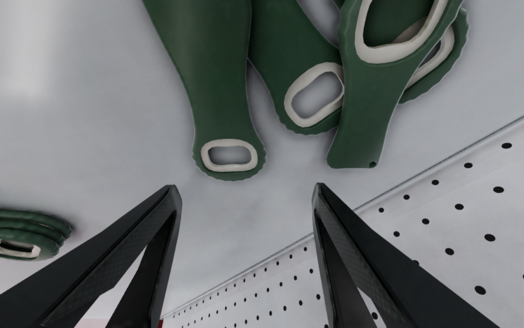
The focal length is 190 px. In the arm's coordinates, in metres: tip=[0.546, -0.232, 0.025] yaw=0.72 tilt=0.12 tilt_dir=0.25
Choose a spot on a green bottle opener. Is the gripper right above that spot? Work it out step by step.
Green bottle opener: pixel (214, 96)
Spot straight below the gripper: (244, 147)
Error right in the image ≈ -0.011 m
Error up in the image ≈ 0.040 m
Image right, in the arm's axes = (cos(yaw), sin(yaw)) = (cos(0.72), sin(0.72)) = (0.752, 0.659)
Image up, in the arm's axes = (-sin(yaw), cos(yaw)) = (-0.659, 0.752)
Move = error right × image right + error up × image up = -0.011 × (0.752, 0.659) + 0.040 × (-0.659, 0.752) = (-0.035, 0.023) m
New position = tip + move = (0.546, -0.232) + (-0.035, 0.023) = (0.511, -0.209) m
Length of the move = √((-0.035)² + 0.023²) = 0.042 m
Lined up (within 0.02 m)? 0.042 ≥ 0.02, so no
